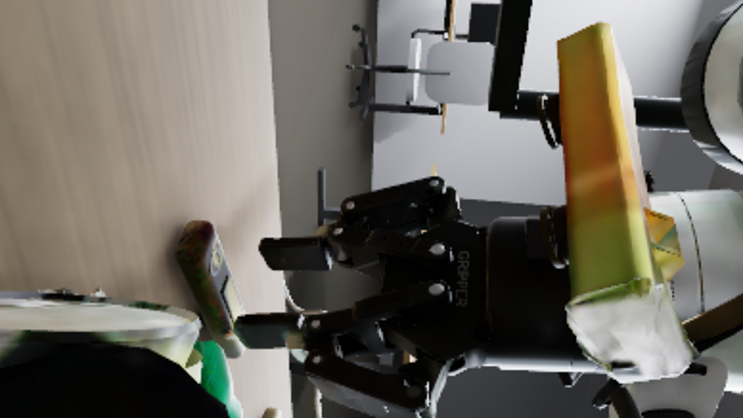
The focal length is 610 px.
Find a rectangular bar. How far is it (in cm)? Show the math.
Pixel: (203, 284)
Edge pixels: (193, 297), (233, 281)
Size in the image = sqrt((233 - 193)**2 + (297 - 281)**2) = 43 px
Actual size ~ 2.3 cm
Distance from the camera = focal length * actual size / size in the image = 610 * 2.3 / 43 = 32.6 cm
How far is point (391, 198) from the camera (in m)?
0.327
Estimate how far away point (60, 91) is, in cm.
19.4
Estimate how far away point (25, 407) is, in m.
0.109
